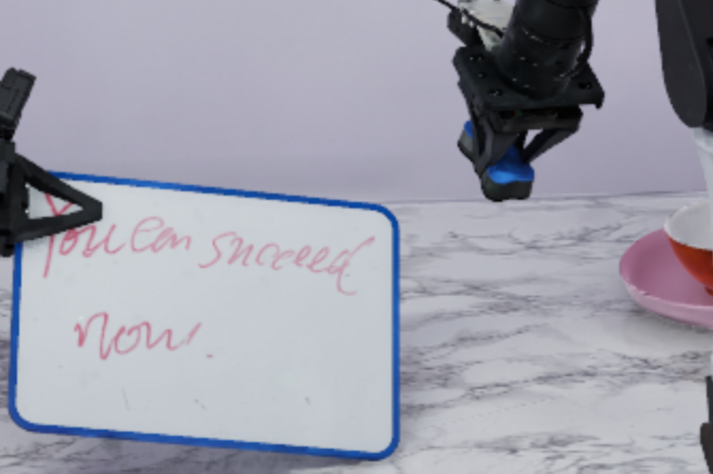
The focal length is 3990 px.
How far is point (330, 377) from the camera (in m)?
3.042
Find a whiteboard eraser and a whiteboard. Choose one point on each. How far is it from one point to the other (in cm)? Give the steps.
Whiteboard eraser: pixel (520, 177), depth ~ 301.3 cm
Whiteboard: pixel (177, 285), depth ~ 303.7 cm
Gap across the image ~ 27.4 cm
Depth gap = 303.7 - 301.3 = 2.4 cm
Distance = sqrt(gap across the image**2 + depth gap**2) = sqrt(27.4**2 + 2.4**2) = 27.5 cm
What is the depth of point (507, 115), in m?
2.952
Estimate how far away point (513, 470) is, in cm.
299.6
